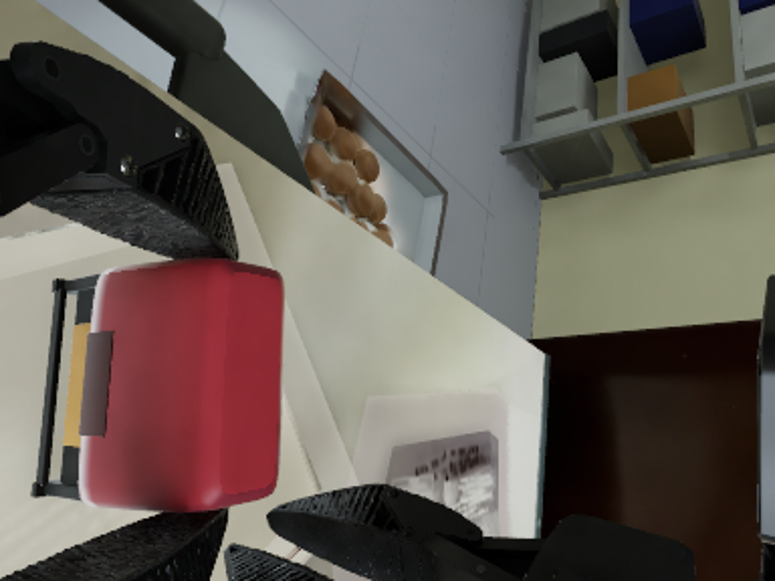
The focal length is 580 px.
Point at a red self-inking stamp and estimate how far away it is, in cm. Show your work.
Location: (202, 406)
Edges: (153, 512), (165, 260)
Size in the image = √((165 - 153)² + (512 - 260)²) = 252 px
Physical size ≈ 6.7 cm
Distance from the camera = focal length · physical size / size in the image = 580 · 6.7 / 252 = 15.4 cm
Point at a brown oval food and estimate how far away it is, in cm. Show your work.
Location: (313, 166)
Edges: (308, 143), (326, 180)
Size in the image = √((326 - 308)² + (180 - 143)²) = 41 px
Physical size ≈ 10.0 cm
Distance from the camera = focal length · physical size / size in the image = 580 · 10.0 / 41 = 141.5 cm
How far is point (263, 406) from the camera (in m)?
0.158
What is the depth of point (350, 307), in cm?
32.7
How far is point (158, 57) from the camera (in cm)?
118.9
